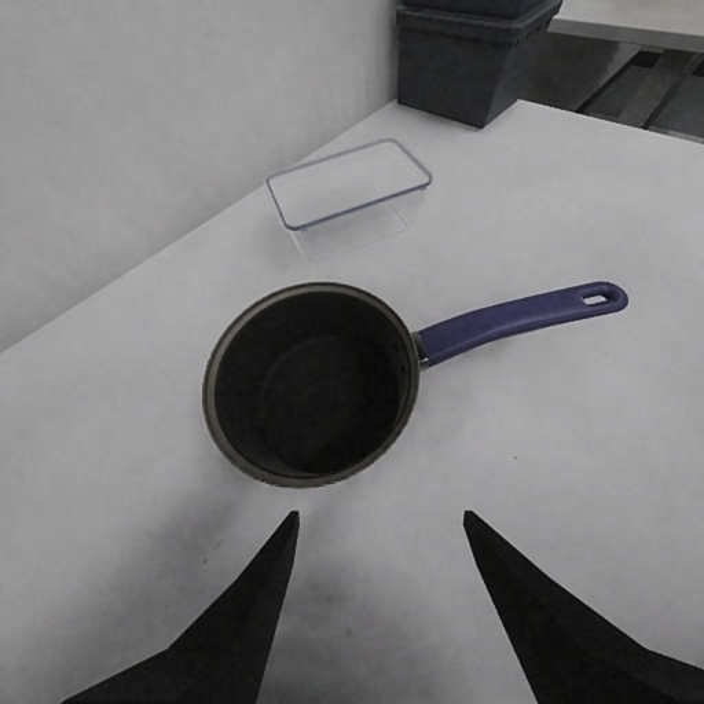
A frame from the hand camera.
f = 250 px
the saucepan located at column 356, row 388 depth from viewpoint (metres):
0.28
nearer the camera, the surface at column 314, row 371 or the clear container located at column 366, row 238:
surface at column 314, row 371
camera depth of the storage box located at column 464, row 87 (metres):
0.46
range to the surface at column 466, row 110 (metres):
0.49
